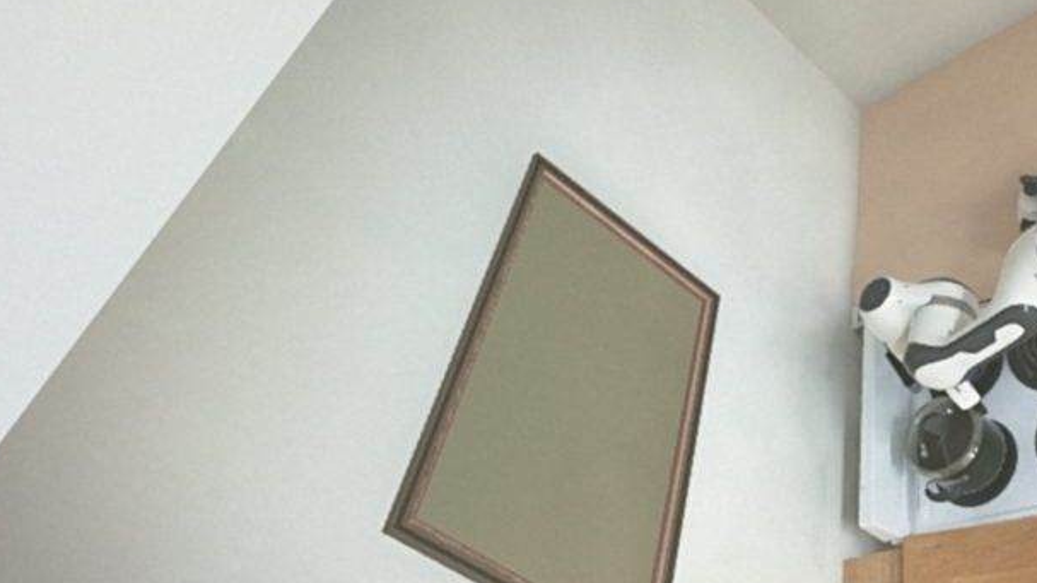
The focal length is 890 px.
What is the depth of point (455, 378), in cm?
149.9
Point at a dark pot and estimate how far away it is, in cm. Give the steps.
Position in the image: (971, 474)
Edge pixels: (929, 499), (1001, 434)
Apparent span = sqrt((1001 - 929)^2 + (499 - 434)^2) = 97 px
True span: about 19.9 cm
Distance = focal length * true span / apparent span = 890 * 19.9 / 97 = 182.6 cm
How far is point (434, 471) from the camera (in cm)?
141.3
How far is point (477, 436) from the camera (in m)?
1.490
